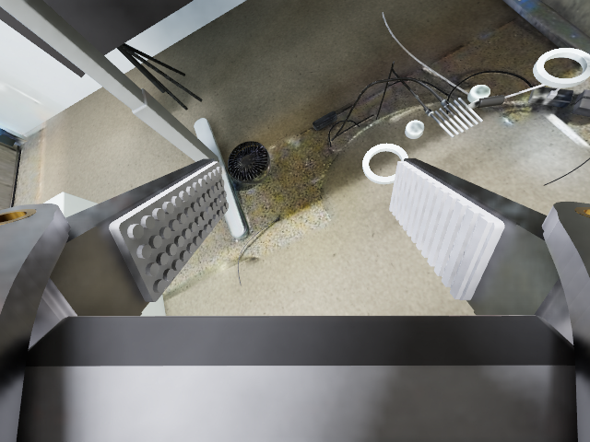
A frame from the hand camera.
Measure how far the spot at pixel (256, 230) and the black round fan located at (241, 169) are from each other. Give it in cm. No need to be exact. 25 cm
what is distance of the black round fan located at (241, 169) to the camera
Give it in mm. 902 mm
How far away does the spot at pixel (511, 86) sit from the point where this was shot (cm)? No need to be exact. 74 cm
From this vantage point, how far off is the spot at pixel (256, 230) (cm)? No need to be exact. 88 cm
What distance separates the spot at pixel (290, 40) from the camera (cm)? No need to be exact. 116 cm
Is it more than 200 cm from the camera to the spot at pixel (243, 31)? No
